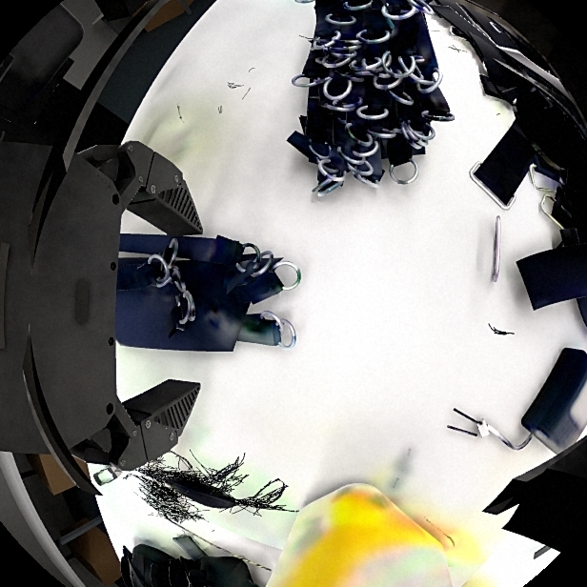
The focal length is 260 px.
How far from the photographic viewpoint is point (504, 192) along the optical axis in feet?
0.488

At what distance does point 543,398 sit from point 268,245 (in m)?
0.260

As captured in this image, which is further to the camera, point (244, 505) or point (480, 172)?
point (244, 505)

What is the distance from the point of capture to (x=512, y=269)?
0.486 ft

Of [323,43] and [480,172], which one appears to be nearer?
[323,43]

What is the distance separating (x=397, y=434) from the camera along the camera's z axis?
0.163 metres

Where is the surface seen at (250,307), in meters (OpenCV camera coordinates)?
(-0.034, 0.011, 0.200)

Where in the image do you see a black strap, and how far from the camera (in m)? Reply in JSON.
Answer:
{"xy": [509, 158], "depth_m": 0.147}

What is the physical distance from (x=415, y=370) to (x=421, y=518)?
0.496 ft

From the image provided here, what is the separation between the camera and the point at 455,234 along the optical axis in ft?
0.534

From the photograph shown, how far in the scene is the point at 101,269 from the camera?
0.208ft

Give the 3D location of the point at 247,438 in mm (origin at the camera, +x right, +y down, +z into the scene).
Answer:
(-40, 124, 193)

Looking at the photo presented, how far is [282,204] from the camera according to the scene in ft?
0.655

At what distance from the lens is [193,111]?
240 mm

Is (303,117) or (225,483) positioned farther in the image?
(225,483)

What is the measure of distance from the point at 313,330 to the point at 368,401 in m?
0.067

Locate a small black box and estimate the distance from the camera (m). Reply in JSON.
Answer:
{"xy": [559, 397], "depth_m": 0.104}

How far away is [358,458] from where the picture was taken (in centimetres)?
16.9

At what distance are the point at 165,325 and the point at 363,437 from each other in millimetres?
187
